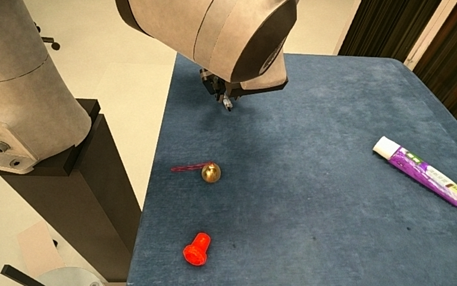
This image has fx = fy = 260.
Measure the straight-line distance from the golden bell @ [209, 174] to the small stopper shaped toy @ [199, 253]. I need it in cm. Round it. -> 13 centimeters
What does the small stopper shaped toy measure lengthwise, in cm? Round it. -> 4 centimeters
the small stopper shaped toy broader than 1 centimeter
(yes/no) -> Yes
